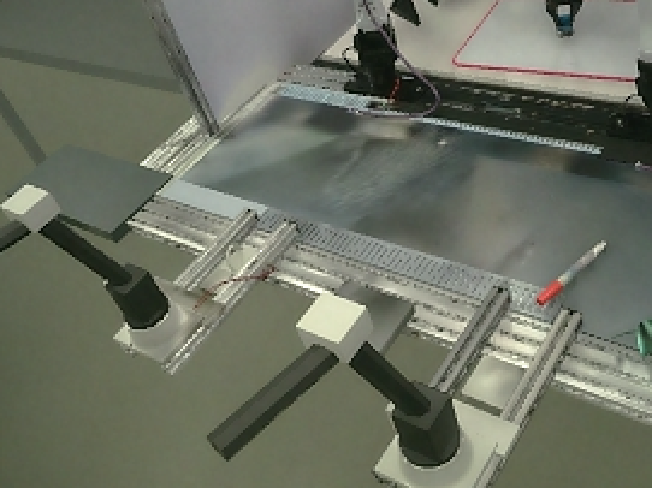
1. Camera distance of the spot at column 636, row 332? No need to be exact.
1.0 m.
2. Camera-to-spot at column 191, row 174 range? No need to be exact.
1.6 m.
3. Distance between the spot at column 585, row 251 and the spot at column 191, row 174 please
No need to be exact.
0.8 m.
4. Is the spot at column 487, row 15 at less than 2.7 m from the camera? Reply YES or NO.
YES.
5. What's the camera depth reading for the spot at column 571, row 193? No need to be exact.
1.2 m.
6. Estimate the camera's range to the spot at column 585, row 251. No need to be exact.
1.1 m.
